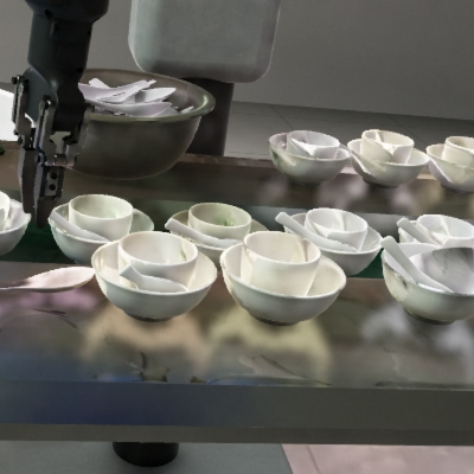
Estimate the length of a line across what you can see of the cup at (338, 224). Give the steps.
Actual size ≈ 7.0 cm
Opposite edges: (307, 213), (365, 235)
Size in pixels = √((365 − 307)² + (235 − 213)²) = 62 px
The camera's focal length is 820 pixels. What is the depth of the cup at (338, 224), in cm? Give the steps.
Distance from the camera = focal length × actual size ÷ size in pixels = 820 × 7.0 ÷ 62 = 92.6 cm
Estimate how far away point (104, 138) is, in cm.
97.2
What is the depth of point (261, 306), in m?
0.709
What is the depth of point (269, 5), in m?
1.188
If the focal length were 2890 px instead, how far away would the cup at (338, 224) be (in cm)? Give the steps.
Distance from the camera = focal length × actual size ÷ size in pixels = 2890 × 7.0 ÷ 62 = 326.3 cm
